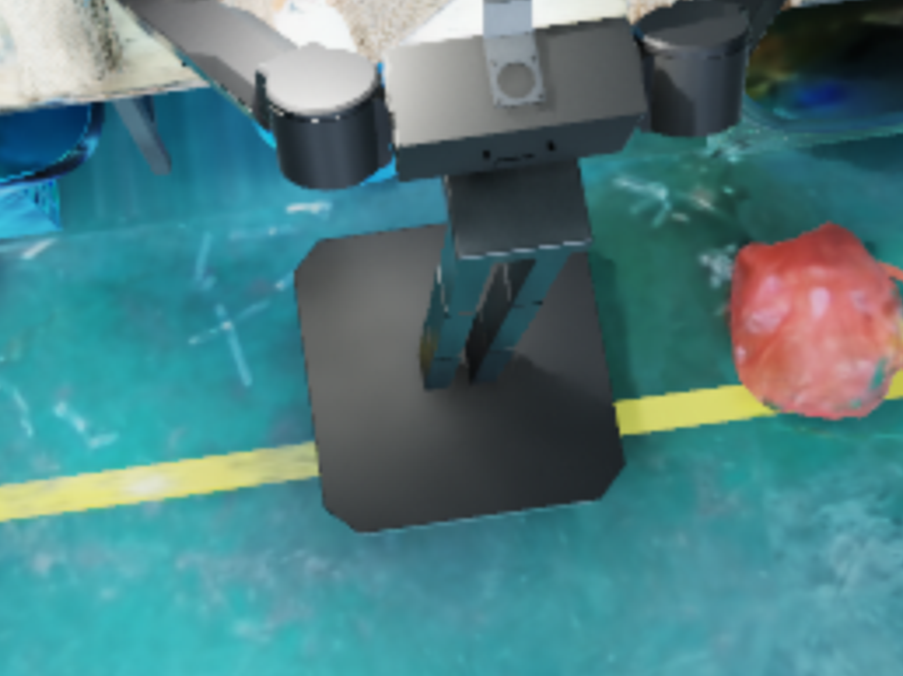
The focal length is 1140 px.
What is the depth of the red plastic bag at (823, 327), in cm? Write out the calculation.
Actual size ≈ 38.9 cm
Endpoints: (805, 235), (842, 416)
Apparent size = √((842 - 805)² + (416 - 235)²) = 185 px
Depth = focal length · actual size / apparent size = 1140 · 38.9 / 185 = 239.7 cm
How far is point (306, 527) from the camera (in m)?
2.496
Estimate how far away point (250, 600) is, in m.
2.468
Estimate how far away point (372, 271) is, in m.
2.337
